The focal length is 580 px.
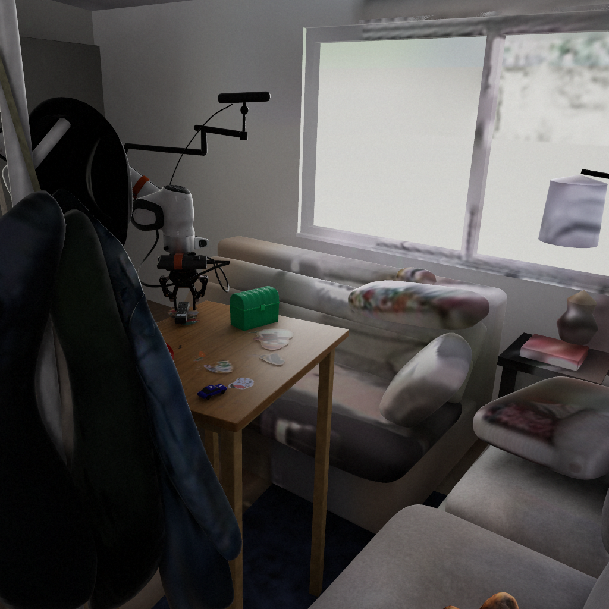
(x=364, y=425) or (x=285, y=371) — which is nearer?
(x=285, y=371)

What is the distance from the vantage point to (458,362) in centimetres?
215.1

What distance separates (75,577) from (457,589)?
33.95 inches

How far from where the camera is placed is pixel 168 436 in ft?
3.114

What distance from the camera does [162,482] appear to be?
107.6cm

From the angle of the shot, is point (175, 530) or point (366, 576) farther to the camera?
point (366, 576)

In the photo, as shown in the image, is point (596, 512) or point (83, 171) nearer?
point (83, 171)

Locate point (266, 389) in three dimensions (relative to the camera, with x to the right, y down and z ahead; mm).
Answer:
(-85, 191, 1289)

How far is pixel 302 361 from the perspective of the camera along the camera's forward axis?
143.6cm

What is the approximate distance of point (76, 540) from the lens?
3.208 feet

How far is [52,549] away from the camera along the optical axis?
932 mm

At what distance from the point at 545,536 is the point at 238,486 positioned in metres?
0.941

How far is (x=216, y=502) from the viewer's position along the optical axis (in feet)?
3.127

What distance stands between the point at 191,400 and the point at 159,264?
1.554 ft

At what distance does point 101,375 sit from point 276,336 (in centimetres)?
69.9

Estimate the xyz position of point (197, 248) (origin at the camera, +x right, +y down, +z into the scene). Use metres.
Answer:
(-0.306, -0.160, 1.644)

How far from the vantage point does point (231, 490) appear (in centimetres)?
125.2
